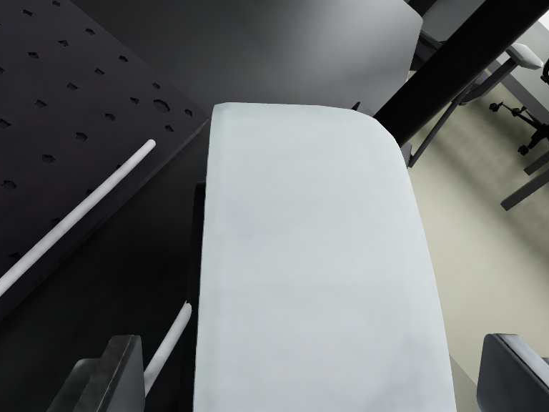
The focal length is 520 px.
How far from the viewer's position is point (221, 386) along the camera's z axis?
137mm

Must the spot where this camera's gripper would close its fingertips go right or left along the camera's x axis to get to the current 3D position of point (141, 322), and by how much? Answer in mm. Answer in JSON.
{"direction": "left", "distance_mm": 68}

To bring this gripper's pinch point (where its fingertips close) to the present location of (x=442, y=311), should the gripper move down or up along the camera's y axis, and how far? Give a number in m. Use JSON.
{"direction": "down", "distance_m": 0.327}

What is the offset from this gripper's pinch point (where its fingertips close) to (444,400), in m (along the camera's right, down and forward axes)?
(0.037, 0.017, 0.000)

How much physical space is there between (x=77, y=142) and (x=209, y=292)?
0.138 m

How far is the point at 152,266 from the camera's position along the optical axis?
0.813 feet

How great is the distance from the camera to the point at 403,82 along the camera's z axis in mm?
637

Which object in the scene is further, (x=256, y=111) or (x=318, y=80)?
(x=318, y=80)

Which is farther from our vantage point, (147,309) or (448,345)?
(448,345)

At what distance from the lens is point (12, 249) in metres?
0.197

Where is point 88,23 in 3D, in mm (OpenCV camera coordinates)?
(-115, -113, 313)

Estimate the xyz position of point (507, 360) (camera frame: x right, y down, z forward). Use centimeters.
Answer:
(5.2, 3.4, 11.7)

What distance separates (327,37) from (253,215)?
463 millimetres

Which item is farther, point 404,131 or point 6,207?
point 404,131

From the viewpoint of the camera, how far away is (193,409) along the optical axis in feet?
0.444

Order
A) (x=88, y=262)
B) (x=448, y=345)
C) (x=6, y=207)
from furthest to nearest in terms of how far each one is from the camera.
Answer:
(x=448, y=345)
(x=88, y=262)
(x=6, y=207)

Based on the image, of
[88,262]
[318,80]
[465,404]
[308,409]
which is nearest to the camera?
[308,409]

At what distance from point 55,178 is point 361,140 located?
138mm

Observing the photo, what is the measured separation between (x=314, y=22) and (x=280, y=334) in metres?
0.506

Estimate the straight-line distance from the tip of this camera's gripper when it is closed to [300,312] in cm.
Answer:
1.0

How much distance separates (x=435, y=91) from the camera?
365 mm

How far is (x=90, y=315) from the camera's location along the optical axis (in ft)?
0.701

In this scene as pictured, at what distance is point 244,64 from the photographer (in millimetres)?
428

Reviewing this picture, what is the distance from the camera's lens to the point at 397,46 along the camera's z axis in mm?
717

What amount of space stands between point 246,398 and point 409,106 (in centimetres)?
29.0

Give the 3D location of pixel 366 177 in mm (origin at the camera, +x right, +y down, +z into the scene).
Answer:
(31, -10, 175)

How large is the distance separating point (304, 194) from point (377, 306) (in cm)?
4.3
